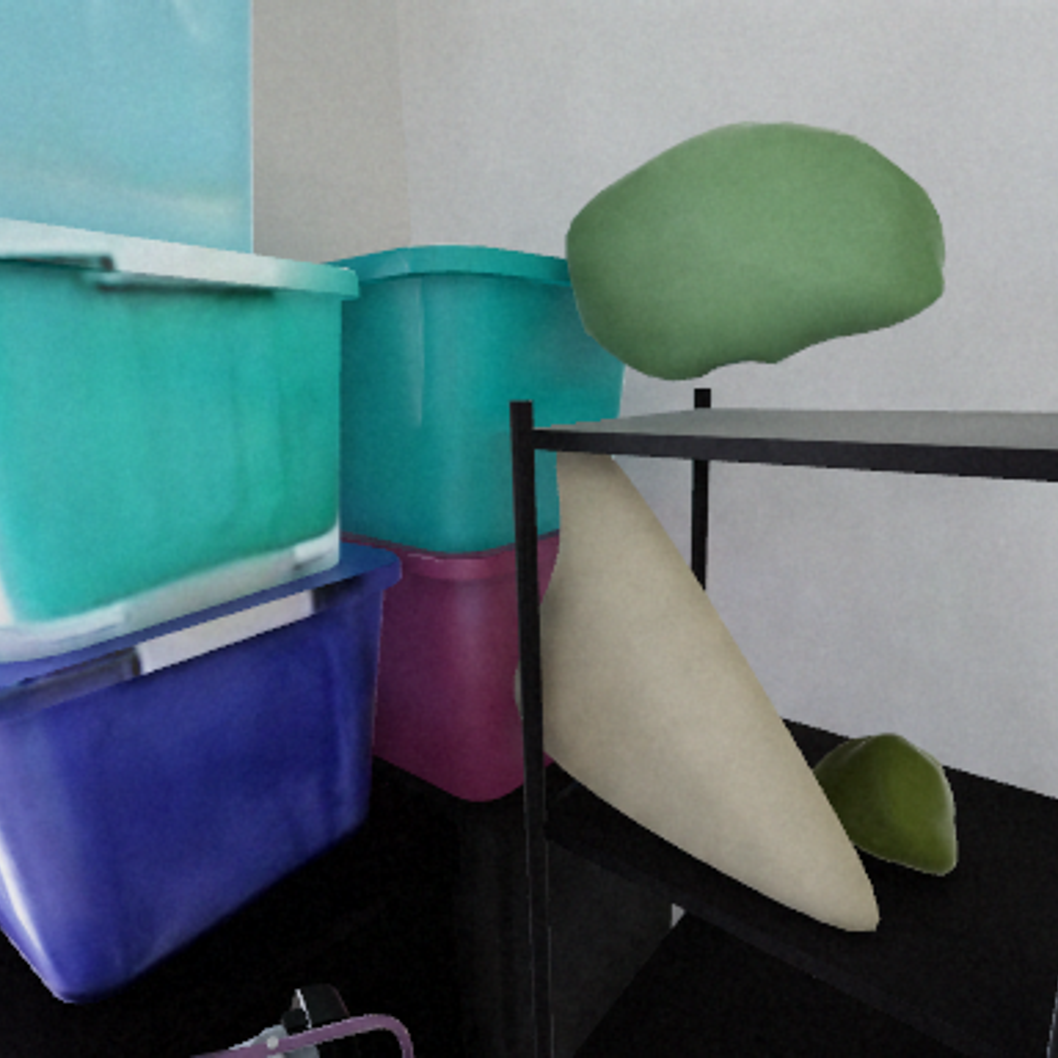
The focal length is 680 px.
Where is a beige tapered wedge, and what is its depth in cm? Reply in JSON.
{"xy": [668, 748], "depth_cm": 57.7}
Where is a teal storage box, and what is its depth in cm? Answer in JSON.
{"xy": [17, 458], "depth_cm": 42.9}
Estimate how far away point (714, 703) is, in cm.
55.7
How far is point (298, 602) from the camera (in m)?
0.584
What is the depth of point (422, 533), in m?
0.706
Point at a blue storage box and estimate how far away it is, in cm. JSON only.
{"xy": [180, 748], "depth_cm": 53.7}
